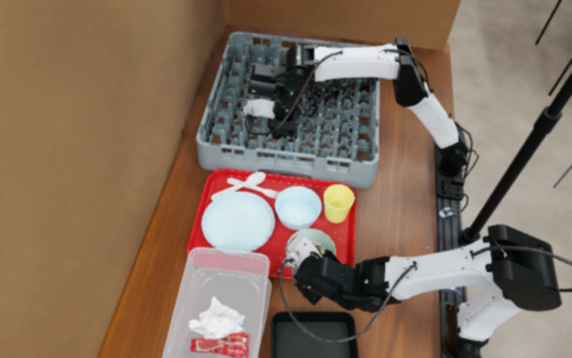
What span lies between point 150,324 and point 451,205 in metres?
0.814

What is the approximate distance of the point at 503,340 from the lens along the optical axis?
182.8cm

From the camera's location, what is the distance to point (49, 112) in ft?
2.419

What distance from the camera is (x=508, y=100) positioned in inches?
103.54

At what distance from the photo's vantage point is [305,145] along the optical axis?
1388mm

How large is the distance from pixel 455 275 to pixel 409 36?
1.142 m

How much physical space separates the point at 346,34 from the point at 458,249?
1136 mm

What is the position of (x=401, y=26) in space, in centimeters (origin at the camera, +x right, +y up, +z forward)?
(39.9, 52.5, 161.8)

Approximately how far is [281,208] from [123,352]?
1.655 ft

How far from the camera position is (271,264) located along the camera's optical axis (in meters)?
1.151

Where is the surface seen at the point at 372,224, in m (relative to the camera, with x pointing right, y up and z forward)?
(0.227, -0.119, 1.233)

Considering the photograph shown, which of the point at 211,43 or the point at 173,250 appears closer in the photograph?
the point at 173,250

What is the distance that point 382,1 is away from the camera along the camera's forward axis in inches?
61.24

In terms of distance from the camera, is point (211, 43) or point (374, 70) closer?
point (374, 70)

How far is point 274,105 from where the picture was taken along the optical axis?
1123 millimetres

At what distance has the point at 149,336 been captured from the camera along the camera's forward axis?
1.044 metres

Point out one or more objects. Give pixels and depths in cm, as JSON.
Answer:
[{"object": "light blue plate", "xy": [244, 229], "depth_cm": 120.4}, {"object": "grey dishwasher rack", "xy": [217, 158], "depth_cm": 128.3}, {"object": "clear plastic bin", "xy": [200, 274], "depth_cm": 112.1}, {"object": "white crumpled tissue", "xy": [208, 326], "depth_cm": 99.9}, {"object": "light blue bowl", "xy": [300, 204], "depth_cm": 125.4}, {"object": "yellow cup", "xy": [334, 210], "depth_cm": 116.1}]

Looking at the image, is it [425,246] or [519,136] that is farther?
[519,136]
